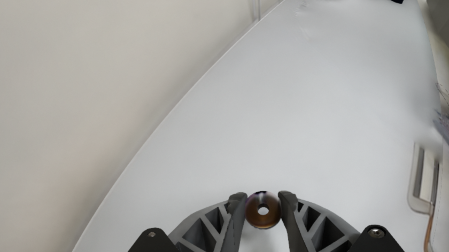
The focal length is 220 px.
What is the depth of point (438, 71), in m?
0.221
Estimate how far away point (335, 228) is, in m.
0.070
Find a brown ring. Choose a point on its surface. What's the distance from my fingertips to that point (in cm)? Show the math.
Where the fingertips would meet: at (263, 204), depth ≈ 11.9 cm
Brown ring: at (264, 197), depth ≈ 11.5 cm
Forward = object depth - fingertip depth = 11.5 - 11.9 = -0.4 cm
Right of the fingertips ≈ 0.0 cm
Down from the fingertips ≈ -0.5 cm
Straight-line distance = sqrt(forward^2 + right^2 + down^2) = sqrt((-0.4)^2 + 0.0^2 + (-0.5)^2) = 0.6 cm
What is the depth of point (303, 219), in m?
0.080
